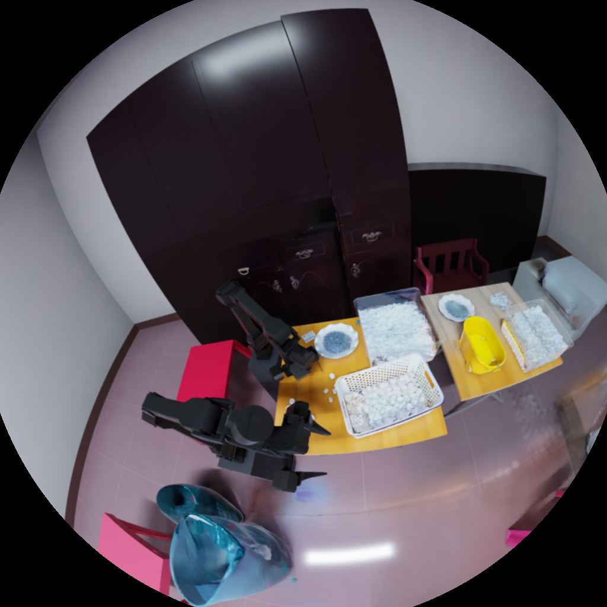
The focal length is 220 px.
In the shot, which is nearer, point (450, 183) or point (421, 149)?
point (450, 183)

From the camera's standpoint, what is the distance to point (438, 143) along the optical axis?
1225 mm

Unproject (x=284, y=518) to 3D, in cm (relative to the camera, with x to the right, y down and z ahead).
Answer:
(-9.4, 109.0, 74.6)

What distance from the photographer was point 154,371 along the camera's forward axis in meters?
1.768

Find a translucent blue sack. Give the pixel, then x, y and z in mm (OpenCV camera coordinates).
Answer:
(268, 550), at (-136, 955, 462)

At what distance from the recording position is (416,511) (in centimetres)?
62.4

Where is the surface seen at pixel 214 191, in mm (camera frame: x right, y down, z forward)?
(-445, -557, 951)

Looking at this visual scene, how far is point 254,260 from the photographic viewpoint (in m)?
1.221

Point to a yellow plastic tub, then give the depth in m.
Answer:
(476, 354), 0.593 m

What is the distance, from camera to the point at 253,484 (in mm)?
921

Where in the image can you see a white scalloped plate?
[318,341]

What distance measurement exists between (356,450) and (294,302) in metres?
0.985

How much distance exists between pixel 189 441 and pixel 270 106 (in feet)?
6.467

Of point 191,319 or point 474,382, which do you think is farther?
point 191,319

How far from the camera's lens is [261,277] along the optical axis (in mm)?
1298

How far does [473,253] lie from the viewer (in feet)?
3.669

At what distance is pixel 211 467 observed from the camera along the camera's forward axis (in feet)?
3.362

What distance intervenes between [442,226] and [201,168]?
1.613m

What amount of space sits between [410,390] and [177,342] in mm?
2148

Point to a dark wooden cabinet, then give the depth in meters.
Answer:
(307, 238), 1.131 meters

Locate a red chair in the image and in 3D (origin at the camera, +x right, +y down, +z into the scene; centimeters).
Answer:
(428, 284), at (69.4, -10.3, 109.4)

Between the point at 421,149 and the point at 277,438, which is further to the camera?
the point at 421,149
